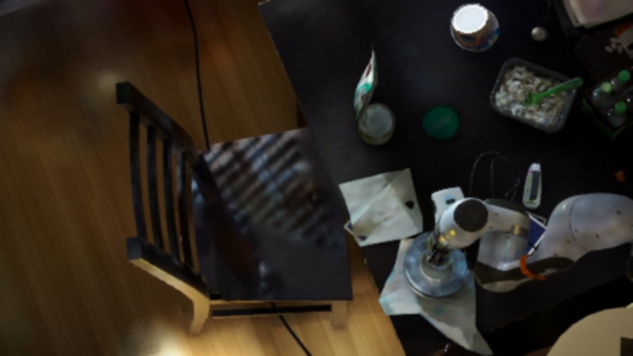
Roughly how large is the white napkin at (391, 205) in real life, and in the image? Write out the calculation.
True span ≈ 16.3 cm
Endpoints: (350, 217), (416, 199)
Span in the image = sqrt((416 - 350)^2 + (217 - 199)^2) = 68 px
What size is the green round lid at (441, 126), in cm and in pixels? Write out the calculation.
True span ≈ 9.0 cm
Endpoints: (441, 103), (441, 140)
Span in the image = 140 - 103 = 37 px
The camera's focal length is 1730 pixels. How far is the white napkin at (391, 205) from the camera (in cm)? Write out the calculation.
Depth = focal length * true span / span in the image = 1730 * 16.3 / 68 = 414.7 cm
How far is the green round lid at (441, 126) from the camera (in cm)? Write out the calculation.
Depth = focal length * true span / span in the image = 1730 * 9.0 / 37 = 420.8 cm
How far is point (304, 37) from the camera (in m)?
4.184
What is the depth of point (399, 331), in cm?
399.7
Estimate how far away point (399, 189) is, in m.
4.076
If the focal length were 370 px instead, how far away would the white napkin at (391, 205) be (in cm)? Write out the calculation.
Depth = focal length * true span / span in the image = 370 * 16.3 / 68 = 88.7 cm
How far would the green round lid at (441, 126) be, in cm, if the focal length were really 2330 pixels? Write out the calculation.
Depth = focal length * true span / span in the image = 2330 * 9.0 / 37 = 566.8 cm
